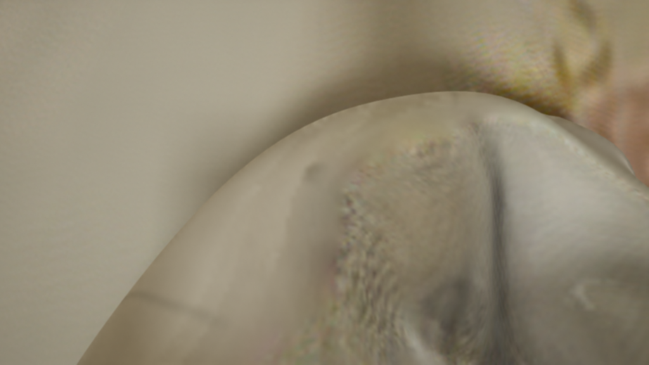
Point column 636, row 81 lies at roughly 255mm from the camera.
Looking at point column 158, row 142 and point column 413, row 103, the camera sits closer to point column 413, row 103.
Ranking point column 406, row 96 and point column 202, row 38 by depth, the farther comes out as point column 202, row 38.
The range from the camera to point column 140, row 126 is 255mm.
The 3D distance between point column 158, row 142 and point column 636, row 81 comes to 164mm.
